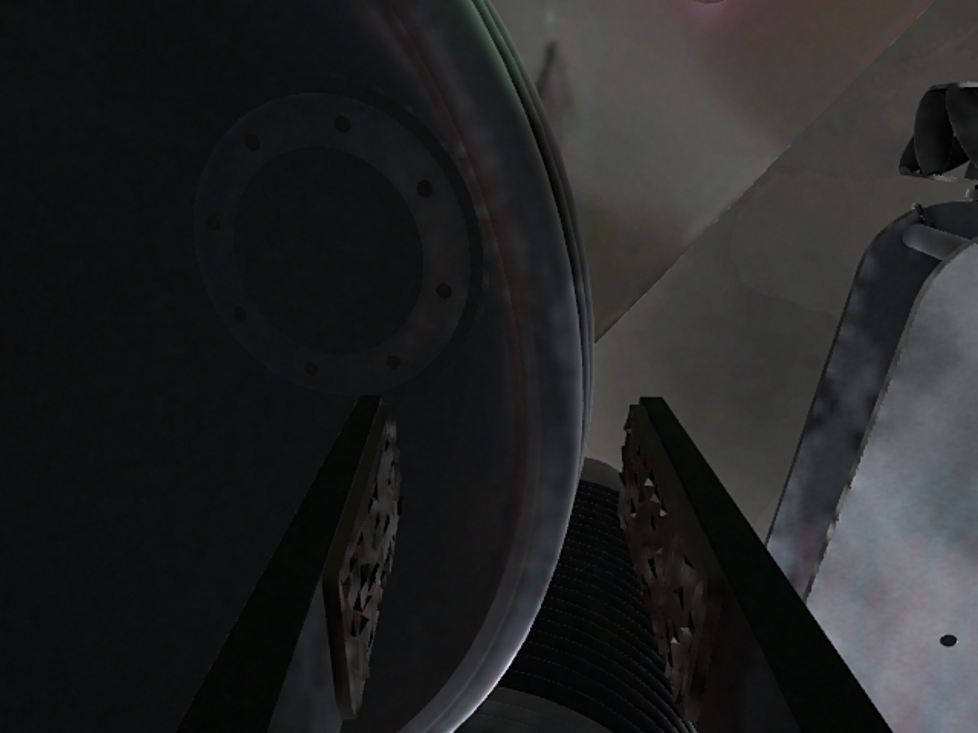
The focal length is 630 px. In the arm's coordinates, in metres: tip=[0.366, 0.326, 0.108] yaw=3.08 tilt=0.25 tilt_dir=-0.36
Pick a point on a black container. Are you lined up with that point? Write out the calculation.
Black container: pixel (501, 713)
Where the gripper would land: (521, 433)
Error right in the image: about -0.043 m
Error up in the image: about -0.290 m
Image right, in the arm's axes = (cos(yaw), sin(yaw)) = (cos(3.08), sin(3.08)) = (-0.998, 0.062)
Image up, in the arm's axes = (-sin(yaw), cos(yaw)) = (-0.062, -0.998)
Move = error right * image right + error up * image up = -0.043 * (-0.998, 0.062) + (-0.290) * (-0.062, -0.998) = (0.061, 0.287) m
Goal = tip + move = (0.366, 0.326) + (0.061, 0.287) = (0.427, 0.613) m
Distance to move = sqrt(0.061^2 + 0.287^2) = 0.293 m
Lined up (within 0.02 m)? 0.293 >= 0.02, so no
